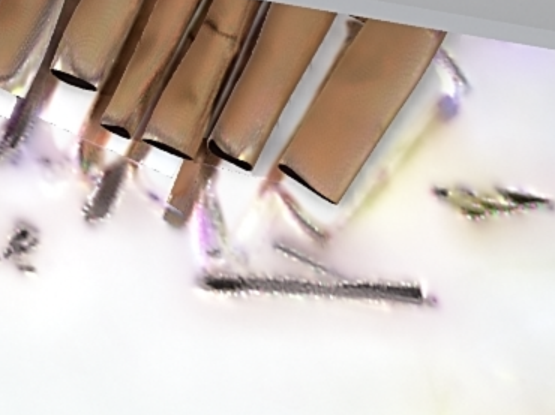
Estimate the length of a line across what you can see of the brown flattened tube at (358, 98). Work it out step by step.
True size ≈ 10.5 cm
Endpoints: (328, 79), (392, 120)
Apparent size = sqrt((392 - 328)^2 + (120 - 79)^2) = 76 px
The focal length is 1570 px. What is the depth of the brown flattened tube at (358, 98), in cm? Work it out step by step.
Depth = focal length * true size / apparent size = 1570 * 10.5 / 76 = 216.9 cm
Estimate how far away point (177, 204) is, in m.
2.156
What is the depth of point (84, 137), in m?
2.161
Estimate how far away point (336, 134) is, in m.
2.157
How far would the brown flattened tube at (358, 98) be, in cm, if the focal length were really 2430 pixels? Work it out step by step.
Depth = focal length * true size / apparent size = 2430 * 10.5 / 76 = 335.7 cm
